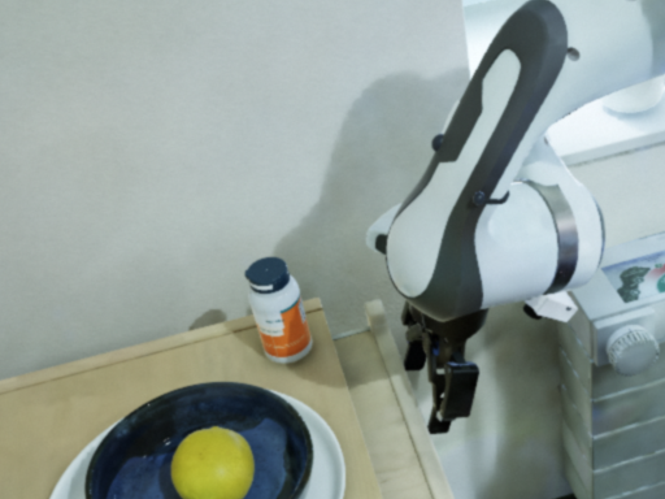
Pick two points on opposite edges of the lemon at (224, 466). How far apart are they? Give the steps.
Actual size ~ 6.7 cm
Edge pixels: (173, 479), (253, 459)
Size in pixels = sqrt((253 - 173)**2 + (479 - 459)**2) = 82 px
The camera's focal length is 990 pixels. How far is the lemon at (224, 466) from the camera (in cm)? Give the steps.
Depth = focal length * actual size / size in pixels = 990 * 6.7 / 82 = 80.9 cm
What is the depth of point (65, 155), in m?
0.99
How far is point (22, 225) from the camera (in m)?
1.02
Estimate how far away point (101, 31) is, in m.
0.92
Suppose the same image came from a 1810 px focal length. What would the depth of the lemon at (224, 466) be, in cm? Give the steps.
Depth = focal length * actual size / size in pixels = 1810 * 6.7 / 82 = 147.9 cm
